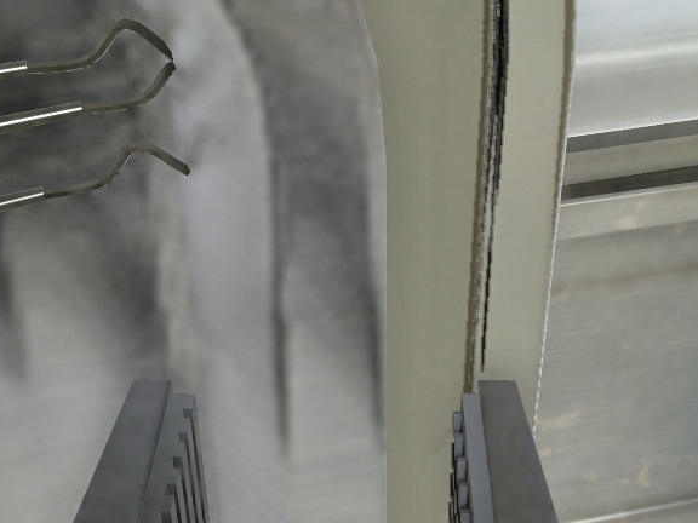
Compute the depth of the spot at x=602, y=430 in camera coordinates. (Unit: cm)
Answer: 43.1 centimetres
What is the Euclidean distance between the spot at x=92, y=149 and the spot at x=399, y=41? (Unit: cm)
Answer: 4.1 centimetres
Which is nearer to the camera, would you say: the spot at x=364, y=252 or the spot at x=383, y=116?
Answer: the spot at x=364, y=252
Distance of the spot at x=697, y=435 from the lens? (Unit: cm)
Answer: 44.2 centimetres
what depth is the spot at x=399, y=41 at
(Unit: cm)
Answer: 14.3 centimetres
